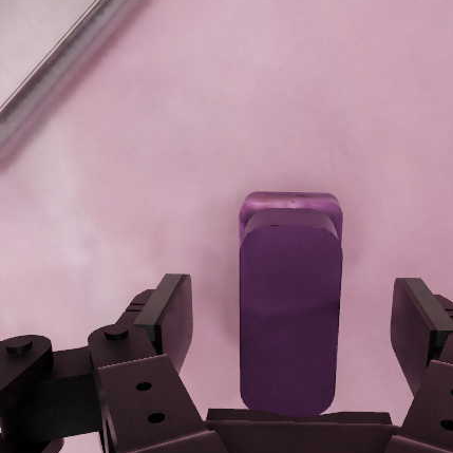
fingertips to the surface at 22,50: 10.8 centimetres
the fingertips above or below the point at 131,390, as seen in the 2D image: above
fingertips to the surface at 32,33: 7.5 centimetres to the left, 7.7 centimetres up, 1.6 centimetres forward
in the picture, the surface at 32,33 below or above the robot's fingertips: above
